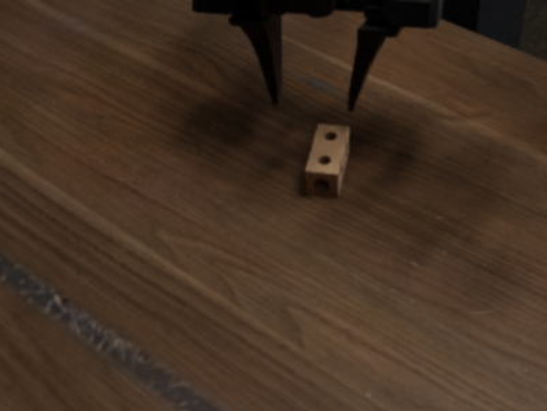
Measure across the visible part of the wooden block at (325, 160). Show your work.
True size ~ 3.2 cm
Edge pixels: (309, 156), (346, 165)
Size in pixels = sqrt((346 - 309)**2 + (165 - 156)**2) = 38 px
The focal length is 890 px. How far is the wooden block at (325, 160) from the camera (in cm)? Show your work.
Distance from the camera = focal length * true size / size in pixels = 890 * 3.2 / 38 = 74.9 cm
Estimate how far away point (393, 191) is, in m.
0.713
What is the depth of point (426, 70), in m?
0.819
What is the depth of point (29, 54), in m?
0.871
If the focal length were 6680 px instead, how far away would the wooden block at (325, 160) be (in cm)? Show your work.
Distance from the camera = focal length * true size / size in pixels = 6680 * 3.2 / 38 = 562.5 cm
